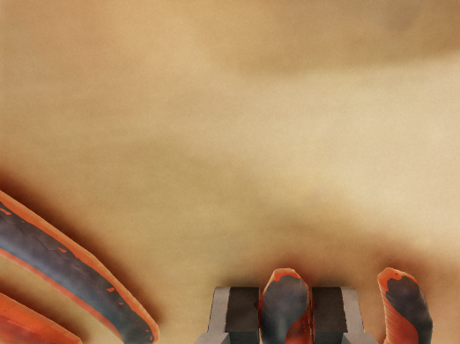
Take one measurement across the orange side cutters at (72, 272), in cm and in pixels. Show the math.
True size ≈ 1.4 cm
Edge pixels: (59, 291), (88, 251)
Apparent size = sqrt((88 - 59)^2 + (291 - 251)^2) = 49 px
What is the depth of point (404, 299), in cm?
10.0
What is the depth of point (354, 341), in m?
0.102
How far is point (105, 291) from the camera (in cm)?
10.6
